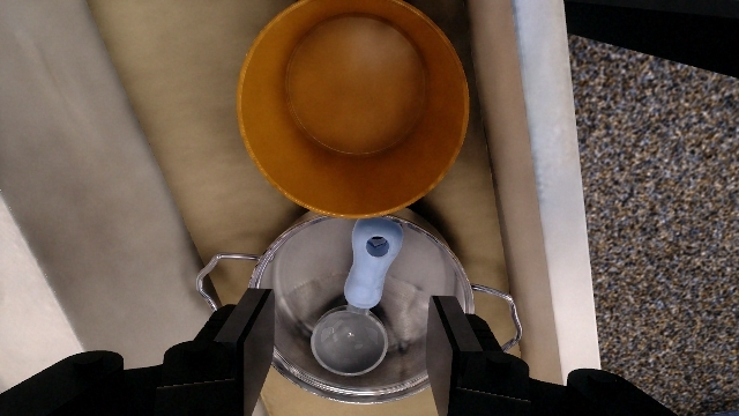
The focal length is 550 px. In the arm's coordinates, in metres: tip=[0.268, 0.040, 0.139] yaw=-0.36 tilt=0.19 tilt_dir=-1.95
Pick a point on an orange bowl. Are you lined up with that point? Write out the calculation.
Orange bowl: pixel (381, 134)
Where the gripper would land: (357, 215)
Gap right in the image ≈ 0.009 m
Gap up in the image ≈ 0.028 m
Image right, in the arm's axes = (cos(yaw), sin(yaw)) = (cos(-0.36), sin(-0.36)) = (0.936, -0.352)
Image up, in the arm's axes = (-sin(yaw), cos(yaw)) = (0.352, 0.936)
Move = gap right * image right + gap up * image up = 0.009 * (0.936, -0.352) + 0.028 * (0.352, 0.936) = (0.018, 0.023) m
Goal = tip + move = (0.268, 0.040) + (0.018, 0.023) = (0.286, 0.063) m
Length of the move = sqrt(0.018^2 + 0.023^2) = 0.029 m
Lined up (within 0.02 m)? 0.029 >= 0.02, so no
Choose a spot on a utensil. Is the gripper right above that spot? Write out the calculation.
Utensil: pixel (338, 344)
Where the gripper would land: (357, 215)
Gap right in the image ≈ -0.006 m
Gap up in the image ≈ -0.079 m
Image right, in the arm's axes = (cos(yaw), sin(yaw)) = (cos(-0.36), sin(-0.36)) = (0.936, -0.352)
Image up, in the arm's axes = (-sin(yaw), cos(yaw)) = (0.352, 0.936)
Move = gap right * image right + gap up * image up = -0.006 * (0.936, -0.352) + (-0.079) * (0.352, 0.936) = (-0.033, -0.072) m
Goal = tip + move = (0.268, 0.040) + (-0.033, -0.072) = (0.235, -0.032) m
Length of the move = sqrt((-0.033)^2 + (-0.072)^2) = 0.079 m
Lined up (within 0.02 m)? 0.079 >= 0.02, so no
